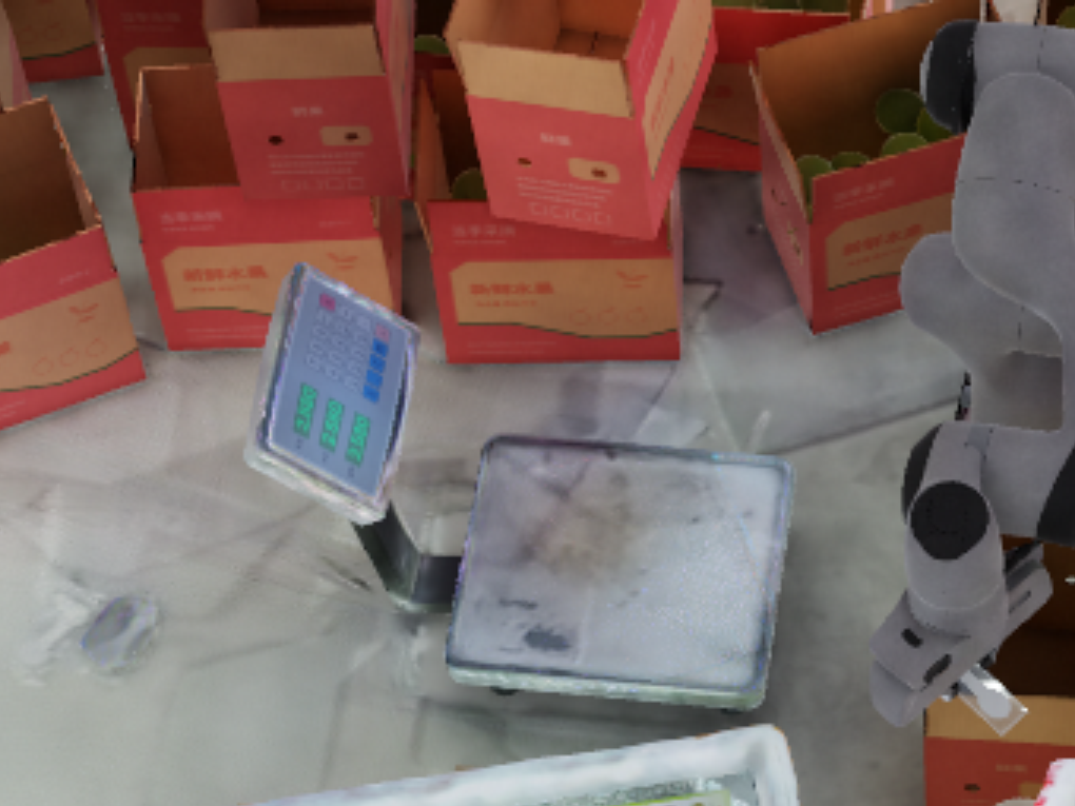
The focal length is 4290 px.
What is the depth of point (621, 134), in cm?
425.6
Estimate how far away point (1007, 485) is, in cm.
380.2
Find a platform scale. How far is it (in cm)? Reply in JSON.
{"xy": [570, 557], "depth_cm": 442.6}
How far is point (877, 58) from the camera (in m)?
4.581
